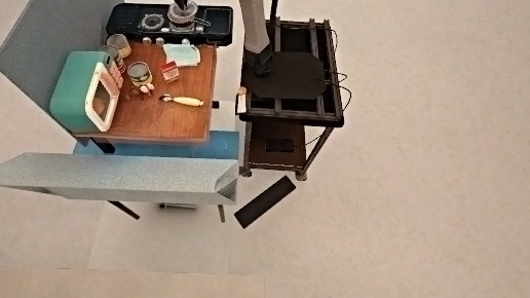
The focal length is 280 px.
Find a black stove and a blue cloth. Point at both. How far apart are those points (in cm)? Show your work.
Black stove: pixel (135, 25), depth ≈ 103.8 cm
Blue cloth: pixel (178, 52), depth ≈ 101.9 cm
Offset in the image plane ≈ 19.6 cm
Depth offset = 103.8 - 101.9 = 1.9 cm
Distance = √(offset in the image plane² + depth offset²) = √(19.6² + 1.9²) = 19.7 cm
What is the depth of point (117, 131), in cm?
85.9
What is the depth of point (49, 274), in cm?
63.4
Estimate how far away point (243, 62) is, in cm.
101.6
